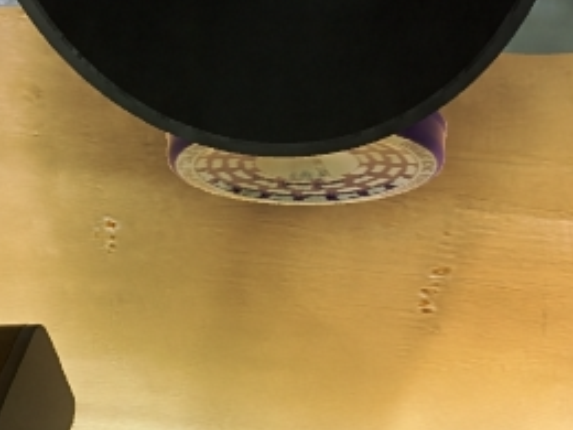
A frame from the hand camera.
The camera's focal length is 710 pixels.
### From where this photo was taken, how far away is the surface at 256,420, in centimetres? Round it.
28 centimetres.

### Can you tell if the surface at 84,135 is closer to the camera than the surface at 100,270? True or false?
True.

### Between the surface at 256,420 and the surface at 84,135, how far is it, in centimetres? Round it.
14 centimetres.

### From this vantage point, how far off is the surface at 565,342, in centimetres? Round it.
25 centimetres.

### Next: the surface at 452,378 or the surface at 1,420, which is closer to the camera?
The surface at 1,420.

### what depth is the surface at 133,135 at
(in centimetres) Round it.
20 centimetres.

### In the actual world, the surface at 1,420 is how far from the surface at 565,342, in centimetres? Round it.
21 centimetres.

